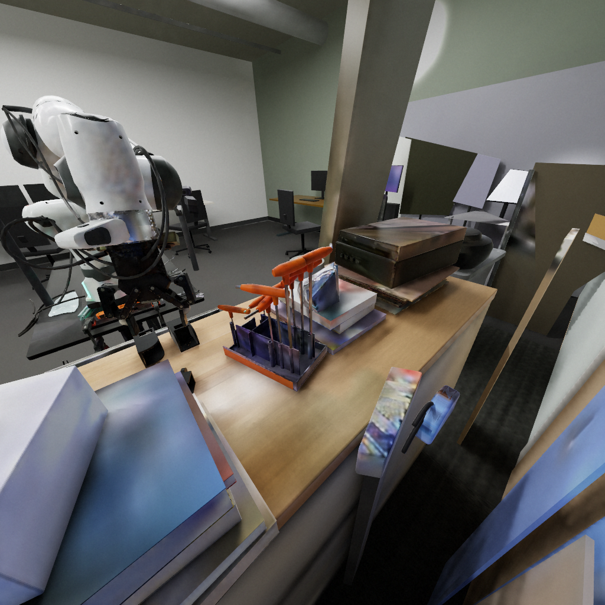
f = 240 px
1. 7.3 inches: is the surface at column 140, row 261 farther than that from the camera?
yes
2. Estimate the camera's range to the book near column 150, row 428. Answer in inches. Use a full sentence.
From the viewpoint of this photo, the book near column 150, row 428 is 8.2 inches away.
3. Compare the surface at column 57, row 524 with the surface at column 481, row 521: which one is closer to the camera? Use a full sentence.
Of the surface at column 481, row 521 and the surface at column 57, row 524, the one nearer the lens is the surface at column 57, row 524.
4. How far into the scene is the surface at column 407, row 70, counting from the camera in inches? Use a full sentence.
The depth of the surface at column 407, row 70 is 27.1 inches.
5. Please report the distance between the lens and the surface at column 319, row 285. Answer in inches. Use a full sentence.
The estimated depth of the surface at column 319, row 285 from the camera is 20.5 inches.
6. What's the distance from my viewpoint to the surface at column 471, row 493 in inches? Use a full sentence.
The surface at column 471, row 493 lies at roughly 42.1 inches from the camera.
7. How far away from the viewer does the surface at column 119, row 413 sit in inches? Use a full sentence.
From the lens, the surface at column 119, row 413 is about 8.7 inches away.
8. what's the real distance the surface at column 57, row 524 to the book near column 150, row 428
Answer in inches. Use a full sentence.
The actual distance between the surface at column 57, row 524 and the book near column 150, row 428 is close to 2.8 inches.
